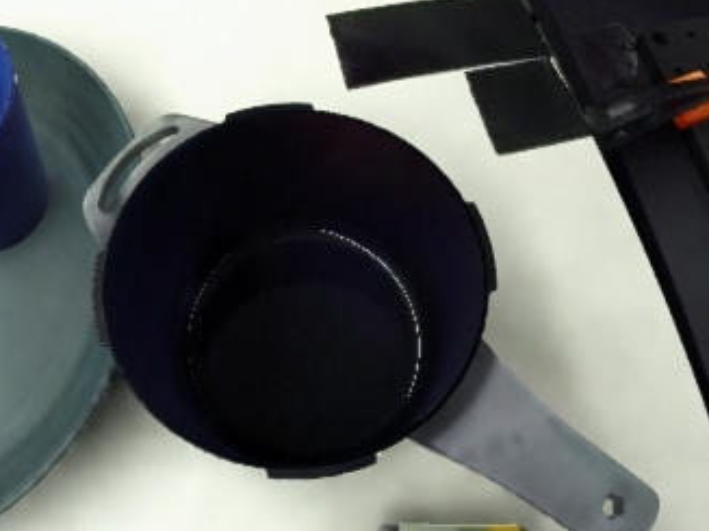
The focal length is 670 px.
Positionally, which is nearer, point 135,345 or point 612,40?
point 135,345

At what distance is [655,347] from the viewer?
269mm

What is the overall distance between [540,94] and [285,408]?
7.54 inches

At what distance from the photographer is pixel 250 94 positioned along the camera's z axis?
311 mm

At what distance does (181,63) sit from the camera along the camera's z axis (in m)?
0.317

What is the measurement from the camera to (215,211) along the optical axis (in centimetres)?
24.9

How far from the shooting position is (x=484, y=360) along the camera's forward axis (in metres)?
0.187

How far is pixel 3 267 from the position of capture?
268mm

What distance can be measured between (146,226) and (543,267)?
0.539 ft

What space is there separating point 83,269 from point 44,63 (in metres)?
0.104

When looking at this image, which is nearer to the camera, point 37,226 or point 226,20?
point 37,226

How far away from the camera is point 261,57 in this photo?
1.048 feet

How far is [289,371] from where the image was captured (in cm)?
26.0

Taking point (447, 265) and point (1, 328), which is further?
point (1, 328)

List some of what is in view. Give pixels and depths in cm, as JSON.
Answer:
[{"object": "black pot", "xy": [248, 317], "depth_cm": 26.8}]

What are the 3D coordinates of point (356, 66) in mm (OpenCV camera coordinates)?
(1, -97, 318)

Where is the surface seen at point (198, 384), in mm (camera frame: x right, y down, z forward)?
(-61, 47, 256)

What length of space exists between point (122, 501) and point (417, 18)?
0.267 meters
